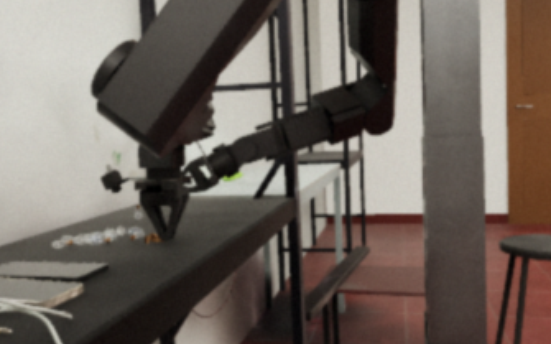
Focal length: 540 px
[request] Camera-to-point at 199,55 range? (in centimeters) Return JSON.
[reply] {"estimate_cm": 56}
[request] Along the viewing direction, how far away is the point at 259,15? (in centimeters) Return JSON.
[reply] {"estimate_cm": 58}
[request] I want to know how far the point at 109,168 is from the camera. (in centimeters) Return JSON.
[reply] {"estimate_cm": 89}
